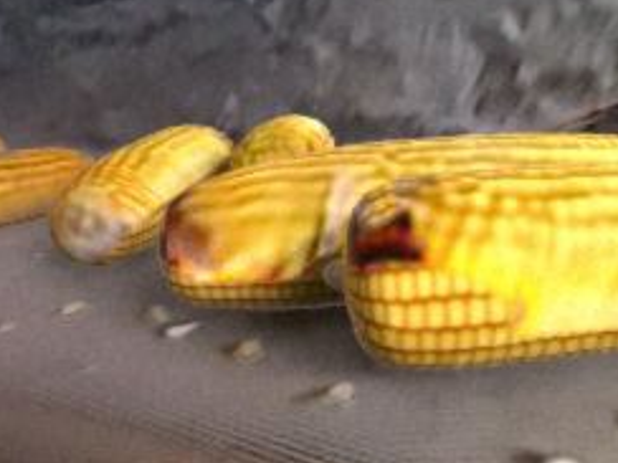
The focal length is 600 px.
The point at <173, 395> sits 182 mm from the camera.
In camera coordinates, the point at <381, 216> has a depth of 143 mm.
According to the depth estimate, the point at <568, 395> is 142 mm from the camera.
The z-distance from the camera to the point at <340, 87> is 492 mm.
